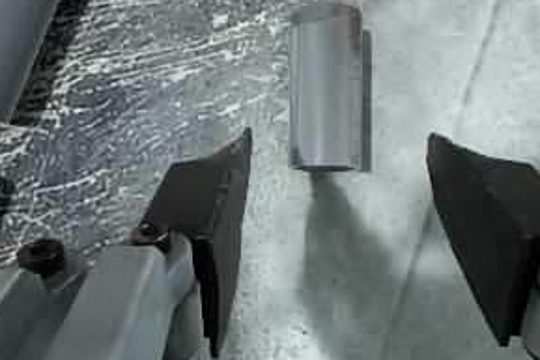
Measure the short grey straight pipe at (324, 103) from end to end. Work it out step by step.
Real size ≈ 5.8 cm
Edge pixels: (323, 171), (327, 1)
Apparent size = √((327 − 323)² + (171 − 1)²) = 170 px
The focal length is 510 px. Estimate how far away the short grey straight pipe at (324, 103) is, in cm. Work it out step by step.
Depth = focal length × real size / apparent size = 510 × 5.8 / 170 = 17.4 cm
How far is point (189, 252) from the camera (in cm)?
6.9
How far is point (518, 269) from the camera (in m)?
0.073
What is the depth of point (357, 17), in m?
0.169
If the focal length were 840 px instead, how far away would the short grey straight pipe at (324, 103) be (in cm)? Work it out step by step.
Depth = focal length × real size / apparent size = 840 × 5.8 / 170 = 28.7 cm
